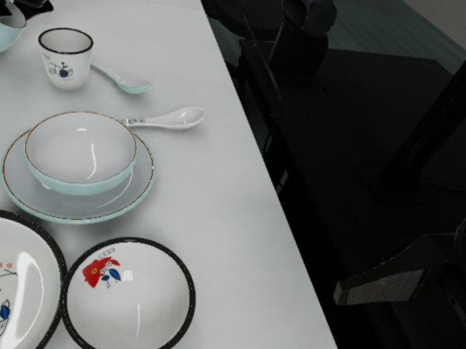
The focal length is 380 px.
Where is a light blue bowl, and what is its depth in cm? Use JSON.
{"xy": [103, 164], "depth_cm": 48.3}
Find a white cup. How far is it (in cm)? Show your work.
Location: (69, 67)
Edges: (65, 28), (65, 89)
Span in the image = 89 − 28 = 61 px
True span ≈ 9.3 cm
Depth = focal length × true span ÷ span in the image = 380 × 9.3 ÷ 61 = 57.9 cm
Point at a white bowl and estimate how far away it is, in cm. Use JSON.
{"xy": [111, 293], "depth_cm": 36.7}
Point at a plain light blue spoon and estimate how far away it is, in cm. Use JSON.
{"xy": [141, 83], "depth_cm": 62.2}
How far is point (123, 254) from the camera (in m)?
0.372
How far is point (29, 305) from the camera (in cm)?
34.6
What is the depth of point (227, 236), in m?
0.454
